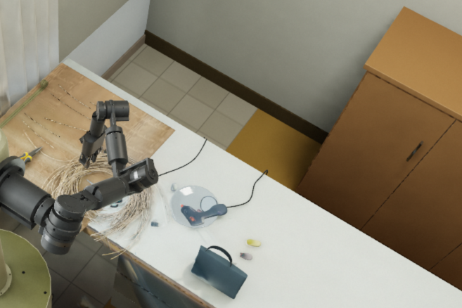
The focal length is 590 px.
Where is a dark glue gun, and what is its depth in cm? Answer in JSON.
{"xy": [194, 215], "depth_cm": 224.7}
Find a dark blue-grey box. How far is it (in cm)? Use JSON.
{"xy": [208, 269], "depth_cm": 208.2}
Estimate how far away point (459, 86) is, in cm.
241.7
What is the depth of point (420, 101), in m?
2.40
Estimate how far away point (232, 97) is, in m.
3.58
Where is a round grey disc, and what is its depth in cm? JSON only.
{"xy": [195, 194], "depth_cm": 232.9}
